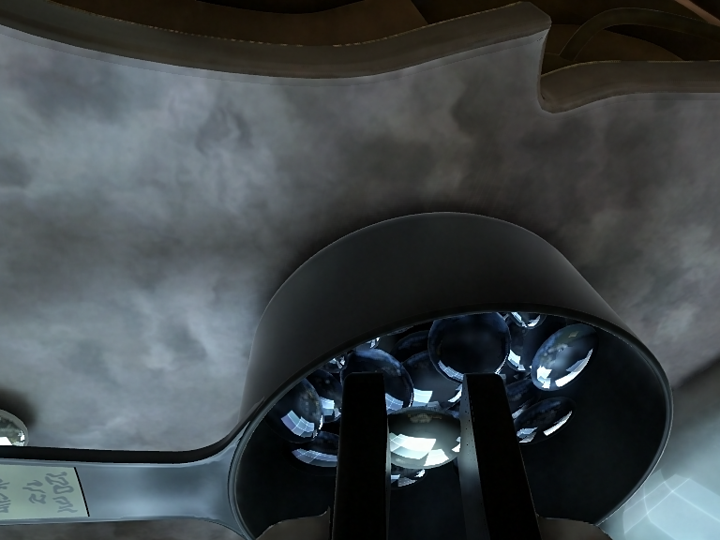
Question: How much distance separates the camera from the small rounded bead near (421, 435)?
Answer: 11.1 cm

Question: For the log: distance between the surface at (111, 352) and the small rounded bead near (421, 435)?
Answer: 7.5 cm

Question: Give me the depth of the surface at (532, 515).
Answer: 8.5 cm

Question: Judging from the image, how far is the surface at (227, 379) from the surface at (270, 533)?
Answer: 6.9 cm

